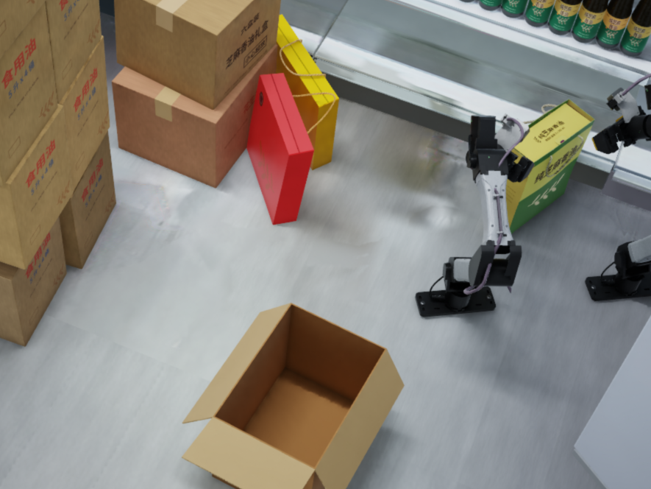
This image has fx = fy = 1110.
(1) Calculate the distance from the yellow green container @ column 546, row 175 to the red gift box @ column 278, row 161.
Solution: It comes to 0.69m.
(2) how far is point column 485, row 191 from the open brown carton @ column 278, row 397 in real life
Solution: approx 0.68m
(3) Is point column 485, row 191 nearer than 5.8m to the camera or not? Answer yes or no.
Solution: yes
(4) From point column 529, row 188, how far is point column 223, row 26?
Solution: roughly 0.88m
(5) From the camera, how far is the open brown carton @ column 278, row 397?
Solution: 2.62m or so.
(6) What distance separates the red gift box @ column 278, row 161 from the camera?
Solution: Somewhere near 2.84m.
(7) Find the depth of the yellow green container @ column 546, row 175.
Solution: The camera is 2.88m from the yellow green container @ column 546, row 175.
(8) Which lies at the greater depth: point column 499, row 193 or point column 529, row 188?
Solution: It would be point column 529, row 188.
